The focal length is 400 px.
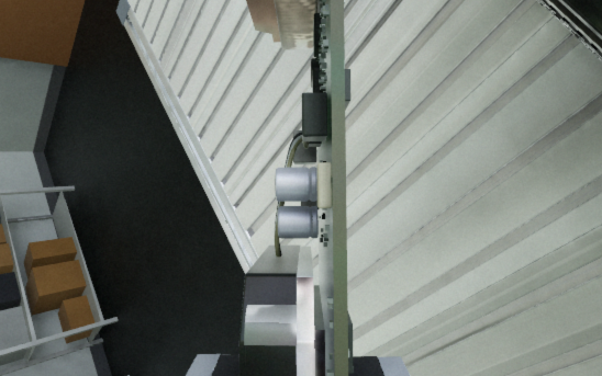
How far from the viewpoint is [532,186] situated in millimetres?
278

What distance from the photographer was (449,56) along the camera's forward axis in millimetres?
310

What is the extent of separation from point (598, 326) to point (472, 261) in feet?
0.28

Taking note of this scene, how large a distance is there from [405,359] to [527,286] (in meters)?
0.14

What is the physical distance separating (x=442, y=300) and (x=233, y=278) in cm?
160.9

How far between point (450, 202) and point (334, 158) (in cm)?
28.3

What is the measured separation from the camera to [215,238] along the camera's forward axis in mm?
1915

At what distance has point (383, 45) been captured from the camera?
1.137 ft

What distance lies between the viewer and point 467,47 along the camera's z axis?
30.1 cm

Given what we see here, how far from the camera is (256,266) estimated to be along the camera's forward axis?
70mm

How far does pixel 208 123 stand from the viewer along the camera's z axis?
546 mm

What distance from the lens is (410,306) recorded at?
34.6cm

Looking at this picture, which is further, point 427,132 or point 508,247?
point 427,132

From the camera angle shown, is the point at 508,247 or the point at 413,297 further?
the point at 413,297

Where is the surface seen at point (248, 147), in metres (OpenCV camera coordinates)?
(-0.065, -0.050, 0.493)

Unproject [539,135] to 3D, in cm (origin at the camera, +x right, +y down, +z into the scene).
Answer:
(15.9, -3.5, 27.3)

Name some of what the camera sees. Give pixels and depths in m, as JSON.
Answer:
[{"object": "graphics card", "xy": [297, 325], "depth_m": 0.059}]

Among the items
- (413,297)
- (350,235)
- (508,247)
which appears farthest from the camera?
(350,235)
